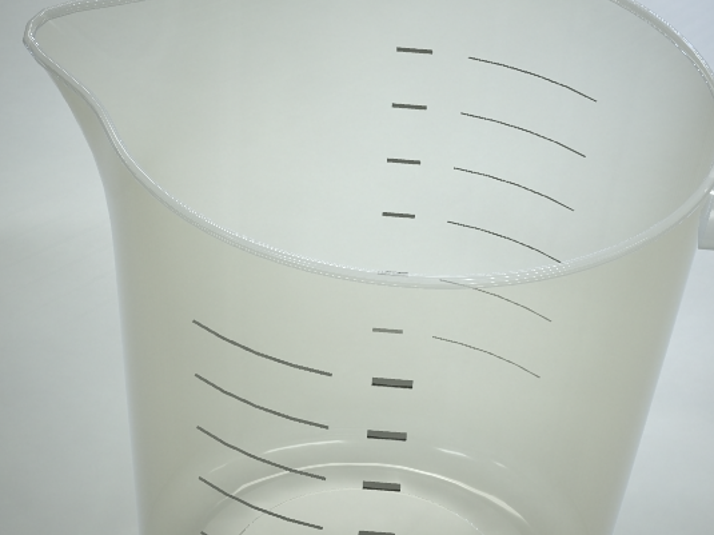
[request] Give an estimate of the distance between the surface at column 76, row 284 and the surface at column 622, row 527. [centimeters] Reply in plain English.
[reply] Measured in 3D, the distance from the surface at column 76, row 284 to the surface at column 622, row 527 is 10.2 centimetres.
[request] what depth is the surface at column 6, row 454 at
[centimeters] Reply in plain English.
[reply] The estimated depth of the surface at column 6, row 454 from the camera is 46.9 centimetres.
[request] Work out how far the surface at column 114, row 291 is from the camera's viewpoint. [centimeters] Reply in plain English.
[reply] From the lens, the surface at column 114, row 291 is about 50.5 centimetres away.
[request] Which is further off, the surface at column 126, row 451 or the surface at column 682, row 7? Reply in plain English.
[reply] Of the surface at column 126, row 451 and the surface at column 682, row 7, the more remote from the camera is the surface at column 682, row 7.
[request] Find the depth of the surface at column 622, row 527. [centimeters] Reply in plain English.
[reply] The surface at column 622, row 527 appears at a camera distance of 46.5 centimetres.
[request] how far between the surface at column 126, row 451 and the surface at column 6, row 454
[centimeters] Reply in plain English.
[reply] The distance of the surface at column 126, row 451 from the surface at column 6, row 454 is about 1.8 centimetres.
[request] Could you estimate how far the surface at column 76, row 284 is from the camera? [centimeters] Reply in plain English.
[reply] Along the camera's viewing axis, the surface at column 76, row 284 is 50.5 centimetres out.
